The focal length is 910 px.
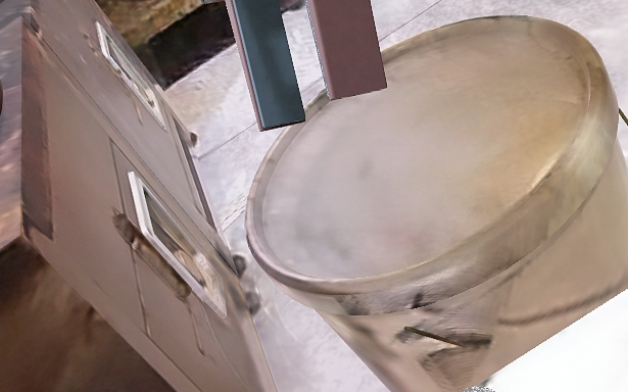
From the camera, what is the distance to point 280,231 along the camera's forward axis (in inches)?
28.72

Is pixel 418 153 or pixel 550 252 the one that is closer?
pixel 550 252

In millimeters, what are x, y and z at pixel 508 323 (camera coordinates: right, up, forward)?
(138, -90, 647)

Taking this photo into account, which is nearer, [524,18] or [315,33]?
[315,33]

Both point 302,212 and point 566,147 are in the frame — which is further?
point 302,212

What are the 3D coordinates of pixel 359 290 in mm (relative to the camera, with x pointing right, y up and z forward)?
(31, -65, 623)

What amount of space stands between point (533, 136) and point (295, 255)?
197 mm

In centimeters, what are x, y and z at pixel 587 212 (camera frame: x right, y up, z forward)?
(19.0, -1.2, 63.5)

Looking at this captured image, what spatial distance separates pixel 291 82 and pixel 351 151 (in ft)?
1.19

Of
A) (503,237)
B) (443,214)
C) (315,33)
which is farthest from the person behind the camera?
(443,214)

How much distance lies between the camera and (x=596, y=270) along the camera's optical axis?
66.0 centimetres

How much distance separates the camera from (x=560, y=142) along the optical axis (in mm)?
635

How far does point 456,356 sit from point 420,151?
6.29 inches

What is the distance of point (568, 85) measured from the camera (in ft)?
2.21

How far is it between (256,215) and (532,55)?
0.26m

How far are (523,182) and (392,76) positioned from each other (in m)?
0.22

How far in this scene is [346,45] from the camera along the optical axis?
12.34 inches

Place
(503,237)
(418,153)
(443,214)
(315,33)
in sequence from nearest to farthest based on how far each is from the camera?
(315,33)
(503,237)
(443,214)
(418,153)

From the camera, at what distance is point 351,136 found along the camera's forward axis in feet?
2.54

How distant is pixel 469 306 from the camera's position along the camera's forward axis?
24.88 inches

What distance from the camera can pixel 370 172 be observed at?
2.377 ft

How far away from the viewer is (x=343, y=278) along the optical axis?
0.65m

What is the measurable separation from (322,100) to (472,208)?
0.805 feet
